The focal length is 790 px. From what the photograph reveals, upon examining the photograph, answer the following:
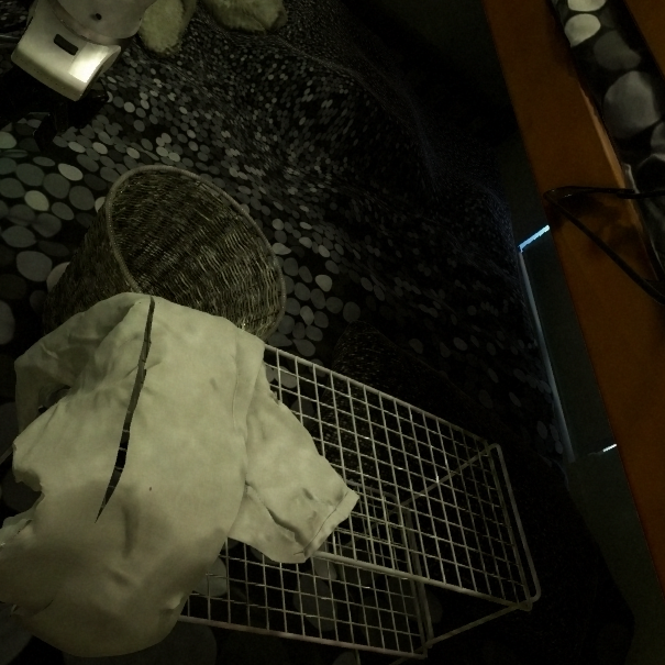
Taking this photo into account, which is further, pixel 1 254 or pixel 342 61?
pixel 342 61

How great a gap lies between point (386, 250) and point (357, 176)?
20.6cm

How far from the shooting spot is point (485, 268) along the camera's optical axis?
221.0 cm

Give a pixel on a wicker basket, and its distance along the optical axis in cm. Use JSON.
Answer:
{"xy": [75, 289], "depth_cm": 104.0}

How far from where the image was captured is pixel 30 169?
1.267m

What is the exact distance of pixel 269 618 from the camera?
3.616 ft

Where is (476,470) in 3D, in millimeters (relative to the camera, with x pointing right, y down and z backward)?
(260, 250, -1426)

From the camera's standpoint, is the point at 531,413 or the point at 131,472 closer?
the point at 131,472

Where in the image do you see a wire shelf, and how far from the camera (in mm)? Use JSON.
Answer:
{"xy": [492, 473], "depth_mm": 1087}

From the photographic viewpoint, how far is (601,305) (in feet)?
2.605

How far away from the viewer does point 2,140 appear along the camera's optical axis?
4.272 ft

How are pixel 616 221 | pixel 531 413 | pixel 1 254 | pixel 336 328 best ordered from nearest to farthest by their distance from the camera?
1. pixel 616 221
2. pixel 1 254
3. pixel 336 328
4. pixel 531 413

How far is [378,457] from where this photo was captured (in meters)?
1.324

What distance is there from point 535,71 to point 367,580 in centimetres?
82.9

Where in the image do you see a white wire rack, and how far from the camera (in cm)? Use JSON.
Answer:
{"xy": [268, 631], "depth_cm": 91.9}

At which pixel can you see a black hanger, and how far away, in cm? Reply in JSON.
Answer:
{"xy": [658, 290], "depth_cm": 53.1}

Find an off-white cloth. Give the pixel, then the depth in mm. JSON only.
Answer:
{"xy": [53, 550], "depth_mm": 659}

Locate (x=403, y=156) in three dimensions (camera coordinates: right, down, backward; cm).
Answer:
(18.4, -45.2, -203.4)

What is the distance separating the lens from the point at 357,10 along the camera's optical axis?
230.9 centimetres

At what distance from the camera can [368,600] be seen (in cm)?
128.4

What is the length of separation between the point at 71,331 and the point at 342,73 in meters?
1.258

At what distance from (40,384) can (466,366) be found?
1.191 m
